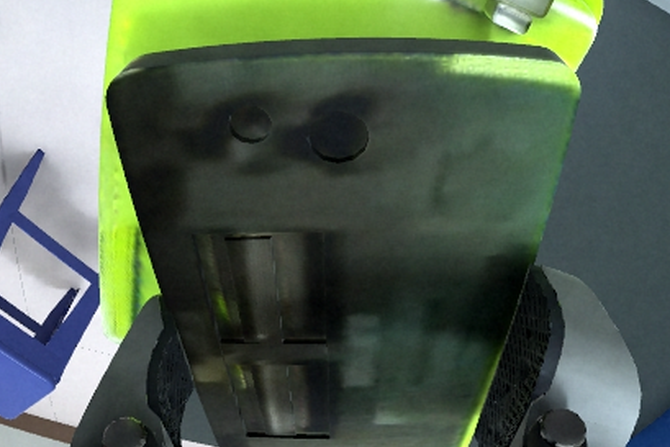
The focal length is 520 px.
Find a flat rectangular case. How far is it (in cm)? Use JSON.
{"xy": [385, 221], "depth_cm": 9.5}
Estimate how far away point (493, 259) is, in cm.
10.1
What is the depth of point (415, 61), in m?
0.07
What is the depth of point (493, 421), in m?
0.12
